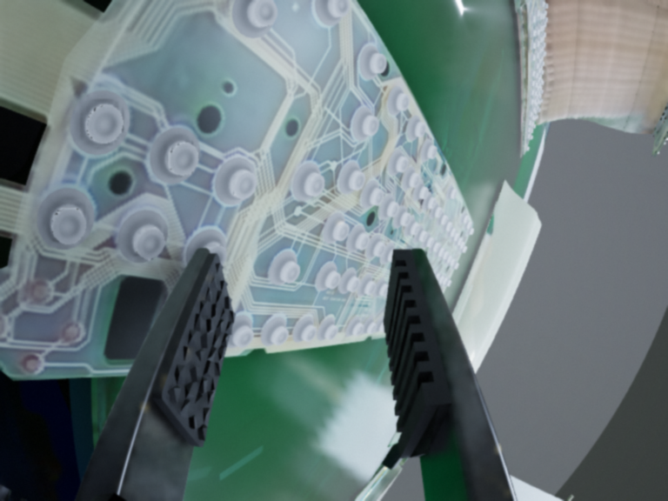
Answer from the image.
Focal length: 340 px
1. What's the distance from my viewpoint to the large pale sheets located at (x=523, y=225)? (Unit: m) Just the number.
0.497
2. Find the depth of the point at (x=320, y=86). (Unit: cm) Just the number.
9.2
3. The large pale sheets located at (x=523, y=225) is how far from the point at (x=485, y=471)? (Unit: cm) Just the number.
55.0
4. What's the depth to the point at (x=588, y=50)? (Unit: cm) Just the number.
32.3
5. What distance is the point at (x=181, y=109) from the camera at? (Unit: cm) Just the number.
6.2
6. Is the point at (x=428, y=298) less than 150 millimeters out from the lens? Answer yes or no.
yes
